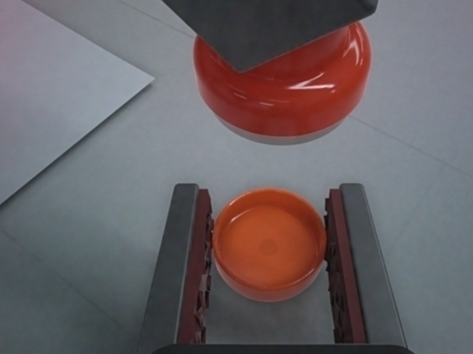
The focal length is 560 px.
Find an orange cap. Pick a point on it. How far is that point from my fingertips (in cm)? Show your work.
Where the fingertips would meet: pixel (268, 214), depth ≈ 12.8 cm
Orange cap: pixel (277, 241), depth ≈ 12.8 cm
Ahead = object depth - fingertip depth = 12.8 - 12.8 = 0.0 cm
Right of the fingertips ≈ 0.2 cm
Down from the fingertips ≈ 0.6 cm
Straight-line distance = √(ahead² + right² + down²) = √(0.0² + 0.2² + 0.6²) = 0.6 cm
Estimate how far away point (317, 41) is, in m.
0.068
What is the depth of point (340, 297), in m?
0.105
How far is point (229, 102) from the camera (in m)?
0.073
